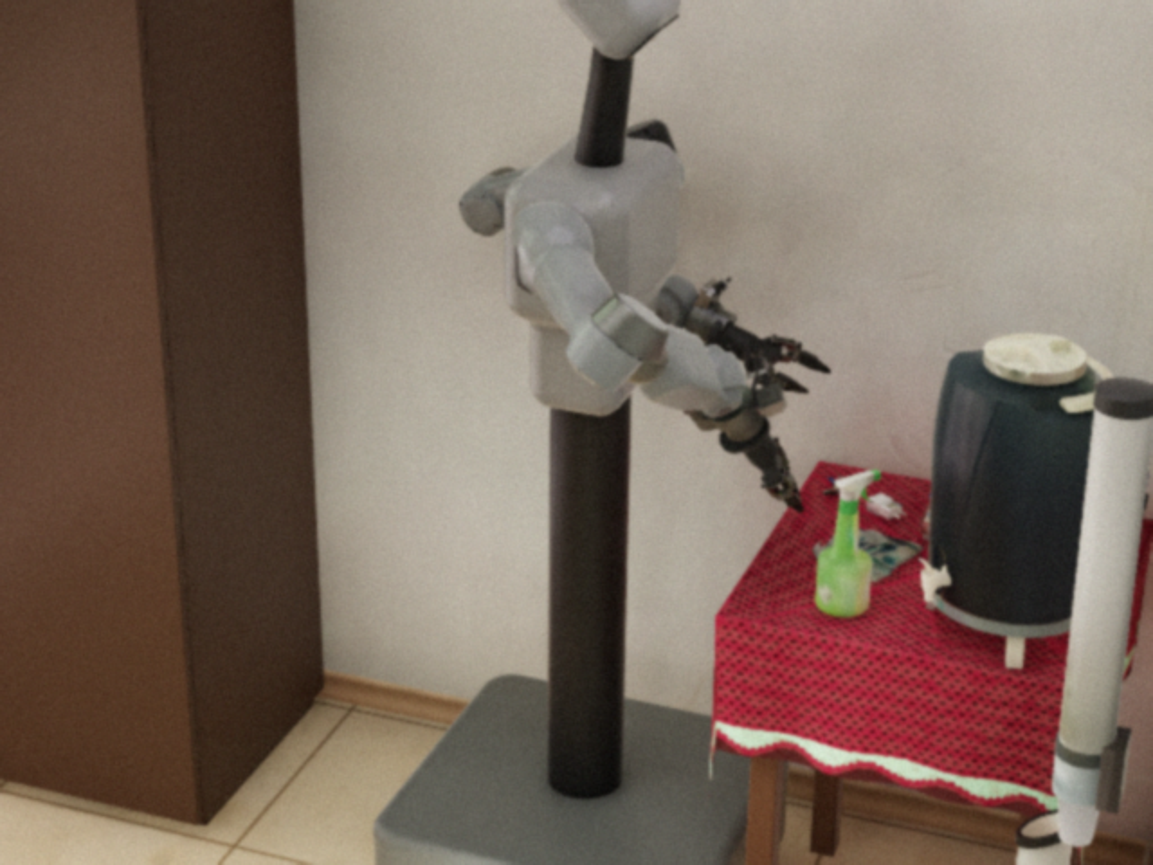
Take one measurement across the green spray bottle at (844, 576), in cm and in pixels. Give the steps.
Real size ≈ 16.0 cm
Edge pixels: (844, 514), (844, 615)
Size in the image = 615 - 514 = 101 px
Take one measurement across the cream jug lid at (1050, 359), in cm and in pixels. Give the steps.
Real size ≈ 14.7 cm
Edge pixels: (983, 359), (1087, 359)
Size in the image = 1087 - 983 = 104 px
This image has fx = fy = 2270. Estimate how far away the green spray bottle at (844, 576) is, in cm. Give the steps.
Distance = focal length × real size / size in the image = 2270 × 16.0 / 101 = 359.6 cm
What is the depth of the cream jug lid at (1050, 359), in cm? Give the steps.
Distance = focal length × real size / size in the image = 2270 × 14.7 / 104 = 320.9 cm
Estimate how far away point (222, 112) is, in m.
3.798
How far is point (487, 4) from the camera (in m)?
3.858
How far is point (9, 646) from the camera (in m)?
4.123
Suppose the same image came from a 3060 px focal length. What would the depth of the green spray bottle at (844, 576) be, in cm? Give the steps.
Distance = focal length × real size / size in the image = 3060 × 16.0 / 101 = 484.8 cm
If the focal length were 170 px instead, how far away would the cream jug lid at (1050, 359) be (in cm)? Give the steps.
Distance = focal length × real size / size in the image = 170 × 14.7 / 104 = 24.0 cm
